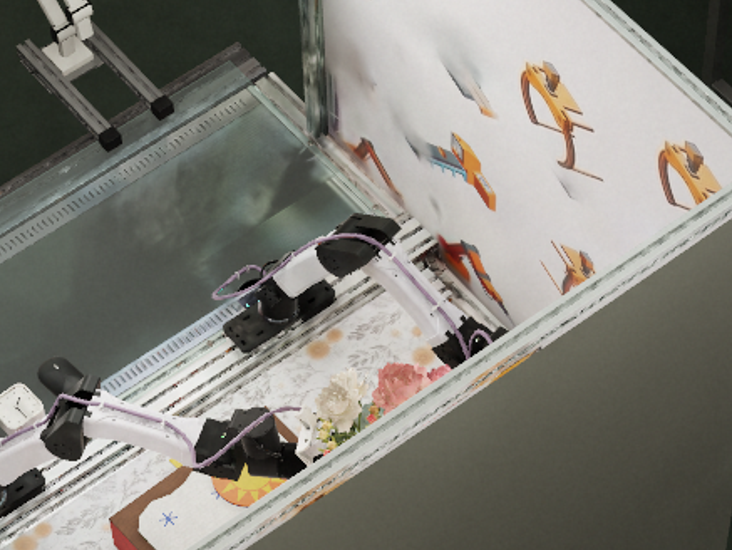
Q: What distance is the white flower sprig seen at (344, 399) from the camera at?
A: 4.3m
B: 2.9m
A: A
Q: please estimate depth for the point at (305, 431)
A: 4.4m
B: 16.2m
C: 8.5m
D: 2.3m
A: A
Q: the depth at the point at (113, 530)?
A: 7.2m
B: 3.2m
C: 10.9m
D: 4.8m
A: D
Q: Checking: how far is the point at (319, 356) from my camera right now?
A: 16.6m
B: 9.2m
C: 2.8m
D: 5.1m
A: D
Q: I want to know how far the point at (322, 46) is from the camera.
A: 5.2m
B: 10.0m
C: 19.2m
D: 2.7m
A: A
Q: Can you tell how far the point at (51, 431) is from the camera?
A: 4.6m
B: 2.6m
A: A
Q: Guess how far the point at (79, 545) is from the lens.
A: 1.2m
B: 4.9m
C: 2.4m
A: B
